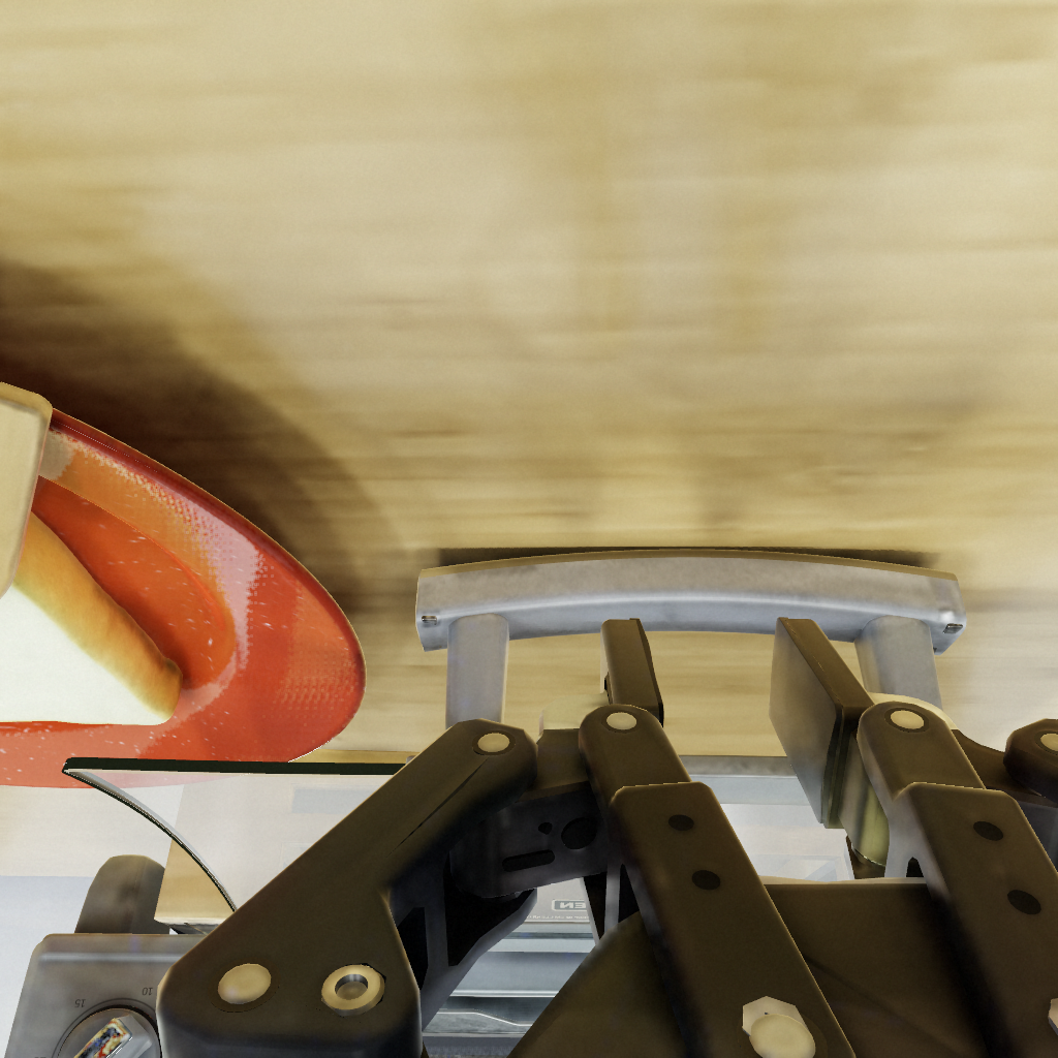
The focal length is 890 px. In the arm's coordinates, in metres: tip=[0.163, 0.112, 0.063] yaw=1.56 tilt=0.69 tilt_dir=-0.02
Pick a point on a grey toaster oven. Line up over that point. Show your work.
Grey toaster oven: at (907, 639)
Spot straight below the gripper: (687, 472)
Error right in the picture: about 0.054 m
Error up in the picture: about -0.032 m
Picture right, in the arm's axes = (cos(yaw), sin(yaw)) = (cos(1.56), sin(1.56)) = (0.011, 1.000)
Picture up, in the arm's axes = (-sin(yaw), cos(yaw)) = (-1.000, 0.011)
Move = error right * picture right + error up * picture up = 0.054 * (0.011, 1.000) + (-0.032) * (-1.000, 0.011) = (0.033, 0.054) m
Goal = tip + move = (0.163, 0.112) + (0.033, 0.054) = (0.196, 0.166) m
Distance to move = sqrt(0.033^2 + 0.054^2) = 0.063 m
Lined up before moving (within 0.02 m)? 0.063 >= 0.02, so no
